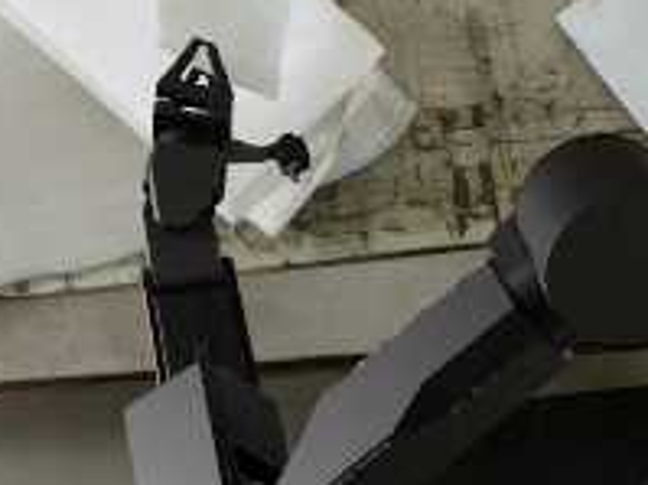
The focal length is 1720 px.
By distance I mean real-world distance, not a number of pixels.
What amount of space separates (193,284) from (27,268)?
417mm

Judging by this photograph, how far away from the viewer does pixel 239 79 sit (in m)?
1.539

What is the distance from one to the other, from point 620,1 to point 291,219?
43.2cm

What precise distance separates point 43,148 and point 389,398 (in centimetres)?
75.3

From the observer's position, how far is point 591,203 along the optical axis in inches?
45.37

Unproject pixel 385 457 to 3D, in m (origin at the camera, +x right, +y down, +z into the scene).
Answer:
(0.044, 0.151, 1.212)

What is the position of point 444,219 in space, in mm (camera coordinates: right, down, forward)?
(131, -25, 1863)

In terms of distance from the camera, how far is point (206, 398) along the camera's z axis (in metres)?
1.299

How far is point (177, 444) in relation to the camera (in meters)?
1.294

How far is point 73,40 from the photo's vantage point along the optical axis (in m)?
1.710

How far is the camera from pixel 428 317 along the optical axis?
1.231m

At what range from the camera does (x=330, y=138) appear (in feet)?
5.799

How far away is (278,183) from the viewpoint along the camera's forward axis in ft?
5.727

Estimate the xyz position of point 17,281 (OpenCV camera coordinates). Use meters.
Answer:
(-0.316, 0.040, 1.810)

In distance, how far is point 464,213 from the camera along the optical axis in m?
1.867
